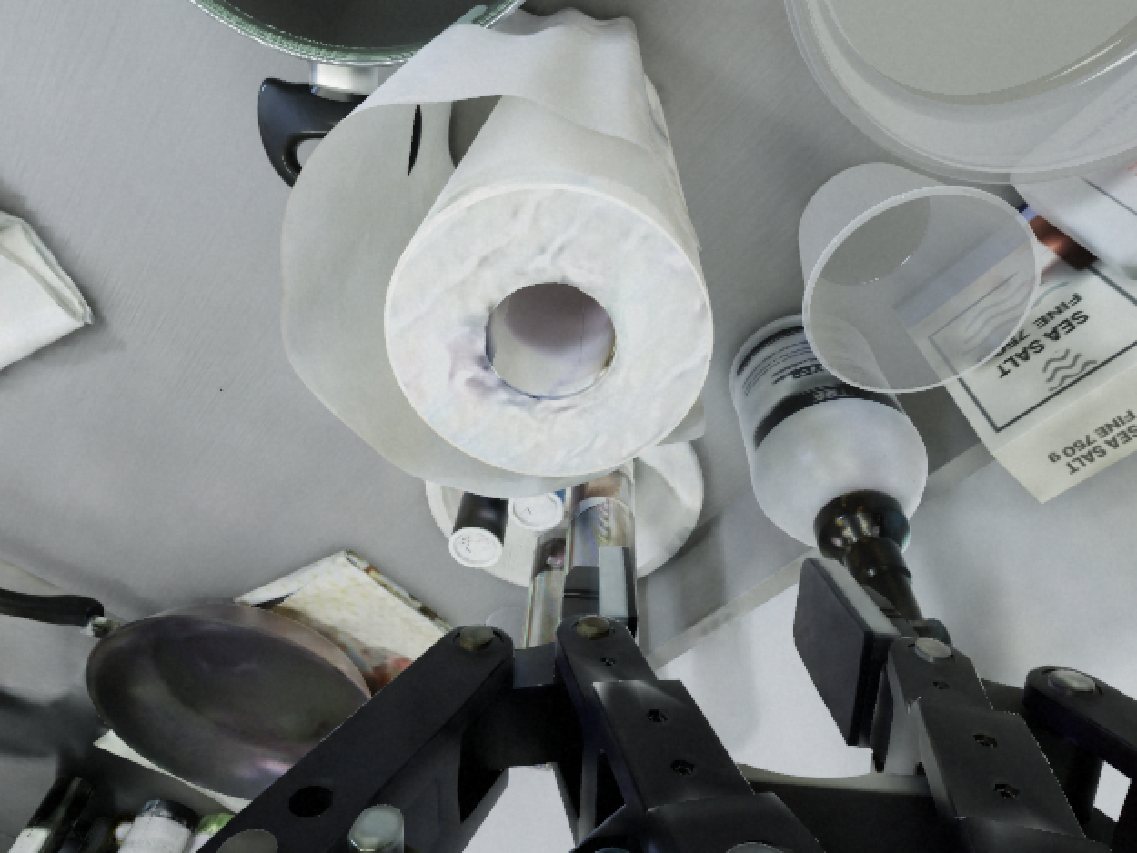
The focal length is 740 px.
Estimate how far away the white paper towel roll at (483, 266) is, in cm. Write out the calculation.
Real size ≈ 16.1 cm
Edges: (422, 47), (546, 492)
Apparent size = √((546 − 422)² + (492 − 47)²) = 462 px
Depth = focal length × real size / apparent size = 740 × 16.1 / 462 = 25.8 cm
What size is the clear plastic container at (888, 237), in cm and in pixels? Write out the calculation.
Real size ≈ 11.9 cm
Edges: (878, 392), (941, 181)
Apparent size = √((941 − 878)² + (392 − 181)²) = 220 px
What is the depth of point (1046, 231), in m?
0.432
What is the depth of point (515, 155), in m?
0.231
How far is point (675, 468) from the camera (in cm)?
58.9
